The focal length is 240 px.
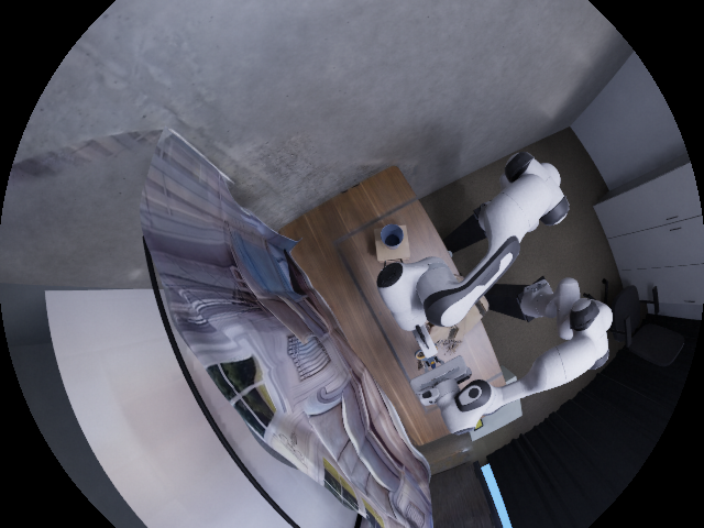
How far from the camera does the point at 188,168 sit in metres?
0.518

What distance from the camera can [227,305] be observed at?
0.523 metres

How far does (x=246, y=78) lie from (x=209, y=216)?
392 millimetres

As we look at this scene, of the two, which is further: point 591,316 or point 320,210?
point 320,210

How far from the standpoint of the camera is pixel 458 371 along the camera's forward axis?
2.251 feet

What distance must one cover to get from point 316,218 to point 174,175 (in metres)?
0.841

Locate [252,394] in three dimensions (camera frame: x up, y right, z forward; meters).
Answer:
(-0.299, -0.228, 0.472)

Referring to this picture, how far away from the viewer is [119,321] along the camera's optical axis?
817 millimetres

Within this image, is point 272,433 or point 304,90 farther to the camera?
point 304,90

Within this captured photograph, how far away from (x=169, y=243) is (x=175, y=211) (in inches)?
3.88

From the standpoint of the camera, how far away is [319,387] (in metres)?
0.687

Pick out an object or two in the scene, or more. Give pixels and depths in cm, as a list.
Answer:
- blue grey cup (391, 234): 108.2 cm

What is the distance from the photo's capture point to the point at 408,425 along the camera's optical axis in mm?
1111

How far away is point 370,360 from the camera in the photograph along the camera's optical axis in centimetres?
117.5

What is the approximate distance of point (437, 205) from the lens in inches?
79.10

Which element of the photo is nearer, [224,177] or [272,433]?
[272,433]

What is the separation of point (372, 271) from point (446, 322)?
0.750m

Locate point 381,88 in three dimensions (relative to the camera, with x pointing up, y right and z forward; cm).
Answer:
(57.5, 9.5, 65.2)
